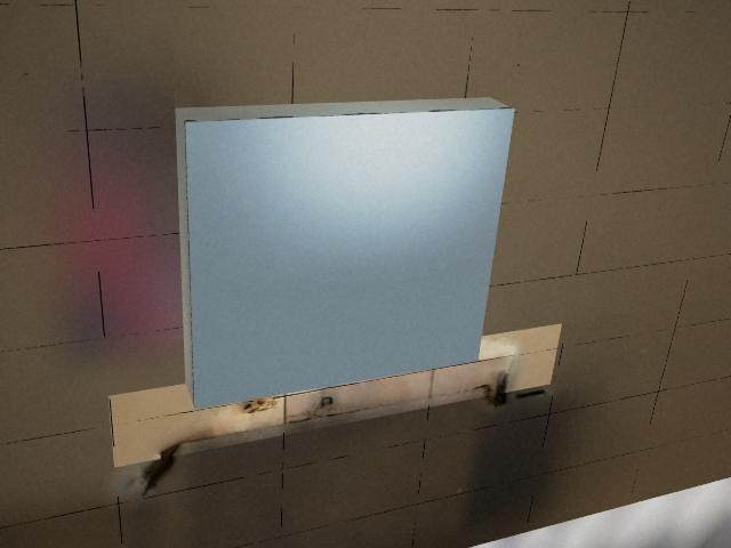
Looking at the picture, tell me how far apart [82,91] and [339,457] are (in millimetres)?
1594

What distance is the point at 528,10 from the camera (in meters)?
2.521

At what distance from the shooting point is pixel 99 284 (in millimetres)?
2364

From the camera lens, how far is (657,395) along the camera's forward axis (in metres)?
3.572

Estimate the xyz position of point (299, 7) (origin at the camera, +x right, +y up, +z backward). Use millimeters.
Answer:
(-182, 738, -2244)

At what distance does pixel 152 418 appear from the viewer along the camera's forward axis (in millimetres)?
2625

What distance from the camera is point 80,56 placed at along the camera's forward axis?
208.2 cm

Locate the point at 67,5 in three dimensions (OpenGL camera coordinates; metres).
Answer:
(-0.742, 0.670, -2.020)

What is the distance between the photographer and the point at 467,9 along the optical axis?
8.008 feet

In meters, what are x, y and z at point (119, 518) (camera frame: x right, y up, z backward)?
(-0.833, -0.829, -2.743)

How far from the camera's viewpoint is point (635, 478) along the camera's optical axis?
3.772 m

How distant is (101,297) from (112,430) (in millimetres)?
480

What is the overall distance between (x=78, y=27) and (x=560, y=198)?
1.685 meters

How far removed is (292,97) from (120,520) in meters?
1.534

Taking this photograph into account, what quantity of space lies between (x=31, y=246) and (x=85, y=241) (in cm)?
14.1

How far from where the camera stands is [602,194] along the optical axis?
2956 mm

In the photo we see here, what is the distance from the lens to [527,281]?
2.995 m
